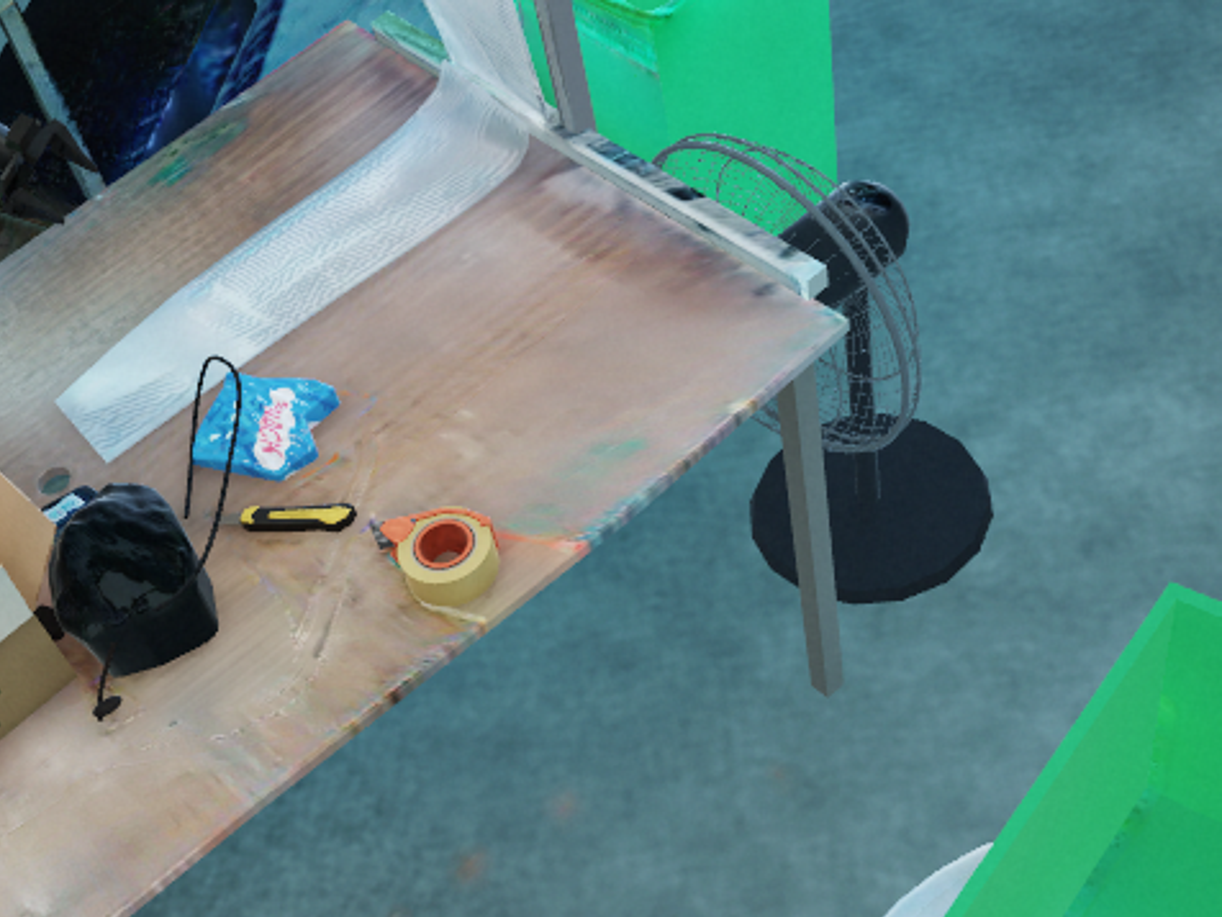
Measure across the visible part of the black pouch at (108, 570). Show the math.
Physical size: about 22.6 cm
Endpoints: (74, 511), (163, 665)
Size in the image = sqrt((163 - 74)^2 + (665 - 511)^2) = 178 px
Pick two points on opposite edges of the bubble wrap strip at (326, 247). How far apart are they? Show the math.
Physical size: about 77.3 cm
Endpoints: (95, 447), (497, 100)
Size in the image = sqrt((497 - 95)^2 + (447 - 100)^2) = 531 px
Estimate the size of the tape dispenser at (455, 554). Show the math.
Physical size: about 11.9 cm
Endpoints: (400, 567), (497, 545)
Size in the image = sqrt((497 - 400)^2 + (567 - 545)^2) = 99 px
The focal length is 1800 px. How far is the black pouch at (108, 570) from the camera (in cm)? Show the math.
Depth = focal length * physical size / size in the image = 1800 * 22.6 / 178 = 228.5 cm
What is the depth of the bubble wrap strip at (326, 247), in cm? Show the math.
Depth = focal length * physical size / size in the image = 1800 * 77.3 / 531 = 262.0 cm
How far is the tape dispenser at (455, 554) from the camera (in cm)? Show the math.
Depth = focal length * physical size / size in the image = 1800 * 11.9 / 99 = 216.4 cm
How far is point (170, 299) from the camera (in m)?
2.595
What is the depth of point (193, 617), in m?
2.182
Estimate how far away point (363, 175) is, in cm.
265.5
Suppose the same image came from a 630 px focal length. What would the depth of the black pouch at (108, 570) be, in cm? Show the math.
Depth = focal length * physical size / size in the image = 630 * 22.6 / 178 = 80.0 cm
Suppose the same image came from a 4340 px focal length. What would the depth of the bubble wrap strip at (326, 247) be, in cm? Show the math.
Depth = focal length * physical size / size in the image = 4340 * 77.3 / 531 = 631.8 cm
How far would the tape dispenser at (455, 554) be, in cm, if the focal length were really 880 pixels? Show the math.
Depth = focal length * physical size / size in the image = 880 * 11.9 / 99 = 105.8 cm
